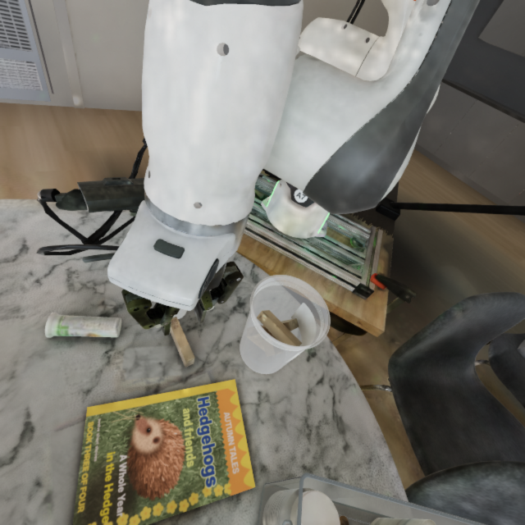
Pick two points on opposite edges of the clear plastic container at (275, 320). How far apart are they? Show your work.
Physical size ~ 15.4 cm
Edges: (239, 345), (319, 293)
Apparent size = sqrt((319 - 239)**2 + (345 - 293)**2) = 95 px
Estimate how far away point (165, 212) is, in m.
0.189
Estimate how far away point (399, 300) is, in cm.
65.5
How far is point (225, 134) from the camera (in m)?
0.147
